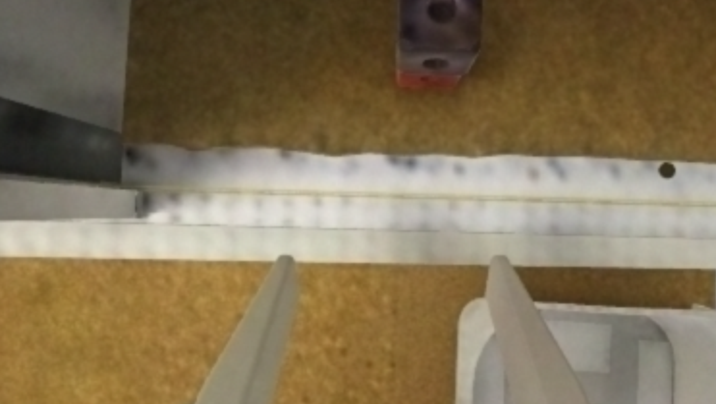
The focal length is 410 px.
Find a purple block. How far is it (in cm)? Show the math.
Location: (442, 10)
Opposite edges: (398, 22), (482, 22)
Size in pixels = 482 - 398 = 84 px
Real size ≈ 3.4 cm
Distance from the camera = focal length * real size / size in pixels = 410 * 3.4 / 84 = 16.6 cm
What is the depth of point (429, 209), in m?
0.229
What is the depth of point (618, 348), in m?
0.451
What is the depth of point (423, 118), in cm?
23.0
